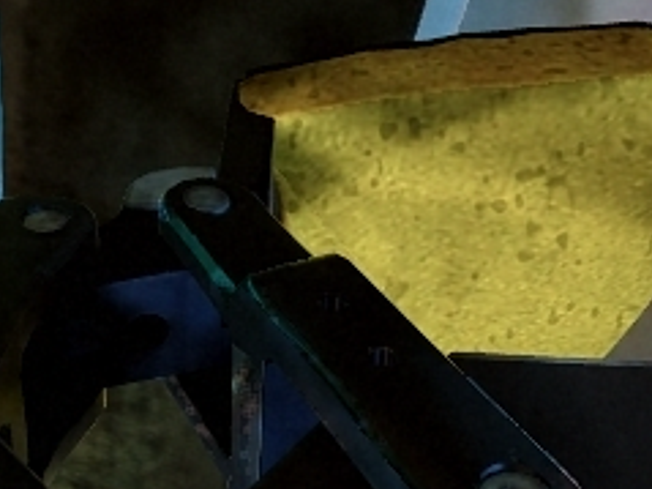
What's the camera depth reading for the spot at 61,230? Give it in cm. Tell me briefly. Somewhere near 11.4 cm.
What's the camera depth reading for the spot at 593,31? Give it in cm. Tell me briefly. Somewhere near 15.4 cm.
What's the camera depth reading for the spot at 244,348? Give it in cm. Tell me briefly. Somewhere near 10.5 cm.
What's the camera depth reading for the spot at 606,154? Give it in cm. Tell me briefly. Somewhere near 15.7 cm.
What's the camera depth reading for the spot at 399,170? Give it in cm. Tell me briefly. Somewhere near 15.6 cm.
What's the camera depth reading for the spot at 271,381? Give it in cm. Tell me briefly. Somewhere near 10.3 cm.
